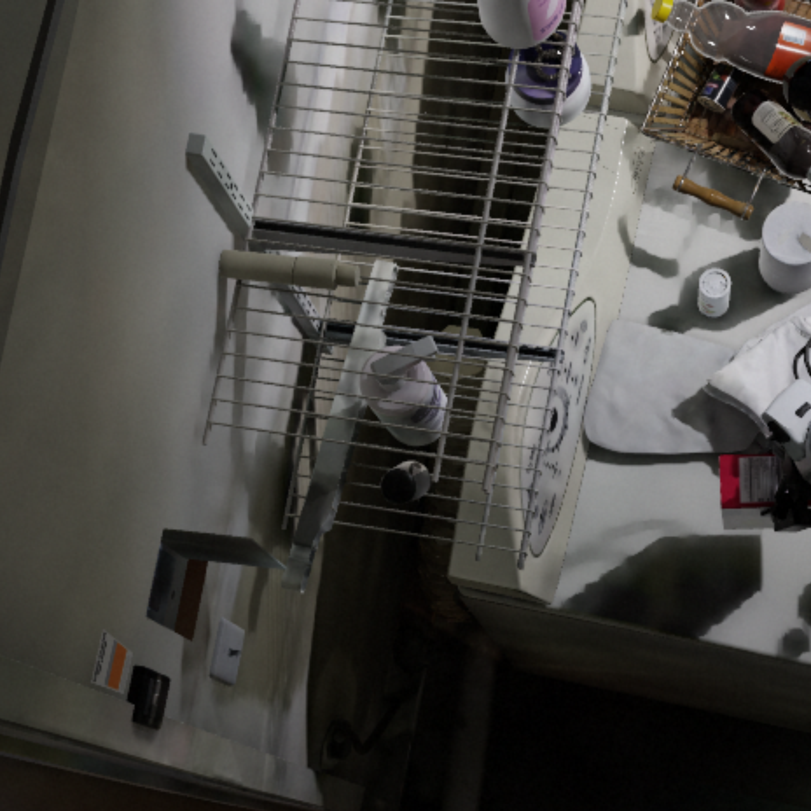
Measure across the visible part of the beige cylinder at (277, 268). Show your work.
Actual span ≈ 15.1 cm
Endpoints: (218, 263), (360, 277)
Span in the image = sqrt((360 - 218)^2 + (277 - 263)^2) = 143 px
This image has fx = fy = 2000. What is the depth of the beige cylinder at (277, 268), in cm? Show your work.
Depth = focal length * actual span / span in the image = 2000 * 15.1 / 143 = 211.2 cm
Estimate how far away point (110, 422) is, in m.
1.83
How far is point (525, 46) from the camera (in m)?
2.09
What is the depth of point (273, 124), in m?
2.15
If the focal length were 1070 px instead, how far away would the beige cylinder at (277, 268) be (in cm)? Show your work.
Depth = focal length * actual span / span in the image = 1070 * 15.1 / 143 = 113.0 cm
